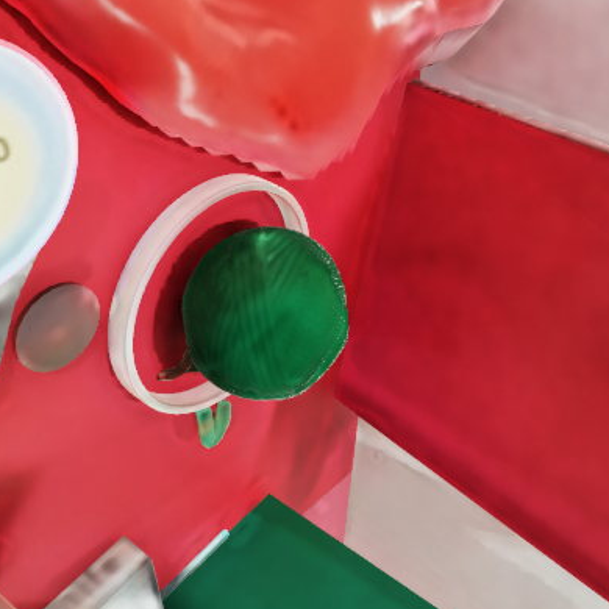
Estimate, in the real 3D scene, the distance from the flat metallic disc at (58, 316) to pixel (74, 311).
0.5 centimetres
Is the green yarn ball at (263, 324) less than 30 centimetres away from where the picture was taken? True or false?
True
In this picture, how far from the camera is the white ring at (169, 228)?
25.4 centimetres
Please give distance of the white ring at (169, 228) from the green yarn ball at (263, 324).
4.0 centimetres
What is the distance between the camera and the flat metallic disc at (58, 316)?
24.3 centimetres
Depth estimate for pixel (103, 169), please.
23.6 centimetres
